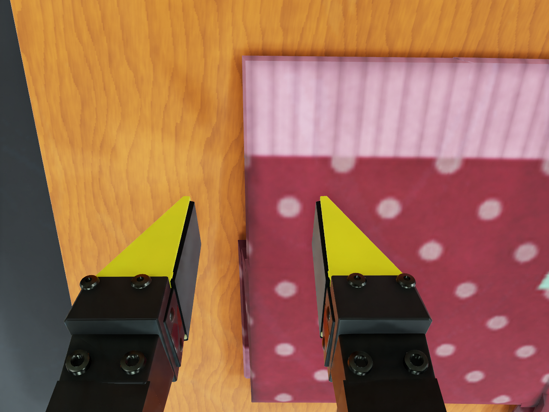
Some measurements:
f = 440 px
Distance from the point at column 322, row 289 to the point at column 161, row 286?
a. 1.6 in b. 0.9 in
a
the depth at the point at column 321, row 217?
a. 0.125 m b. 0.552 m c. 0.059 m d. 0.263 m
a
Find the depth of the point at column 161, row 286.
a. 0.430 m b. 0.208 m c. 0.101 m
c
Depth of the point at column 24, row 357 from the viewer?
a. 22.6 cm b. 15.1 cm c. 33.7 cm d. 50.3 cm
c
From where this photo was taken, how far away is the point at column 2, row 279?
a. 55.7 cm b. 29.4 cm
b
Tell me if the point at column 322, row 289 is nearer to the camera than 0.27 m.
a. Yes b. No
a
